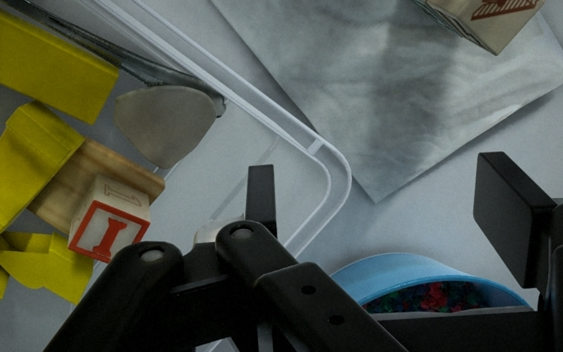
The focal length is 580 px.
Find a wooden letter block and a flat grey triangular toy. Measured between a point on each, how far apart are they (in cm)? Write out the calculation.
Wooden letter block: pixel (97, 214), depth ≈ 27.9 cm
Flat grey triangular toy: pixel (138, 115), depth ≈ 29.3 cm
Gap across the image ≈ 5.1 cm
Depth gap = 29.3 - 27.9 = 1.4 cm
Straight-line distance = √(gap across the image² + depth gap²) = √(5.1² + 1.4²) = 5.3 cm
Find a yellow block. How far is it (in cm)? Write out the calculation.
Location: (47, 59)
Edges: (31, 97), (61, 38)
Size in the image = √((61 - 31)² + (97 - 38)²) = 66 px
Physical size ≈ 3.1 cm
Distance from the camera = focal length · physical size / size in the image = 580 · 3.1 / 66 = 27.2 cm
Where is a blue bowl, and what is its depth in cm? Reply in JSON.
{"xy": [362, 282], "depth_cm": 33.5}
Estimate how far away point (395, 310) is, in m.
0.359
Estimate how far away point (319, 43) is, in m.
0.301
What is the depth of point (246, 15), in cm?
28.9
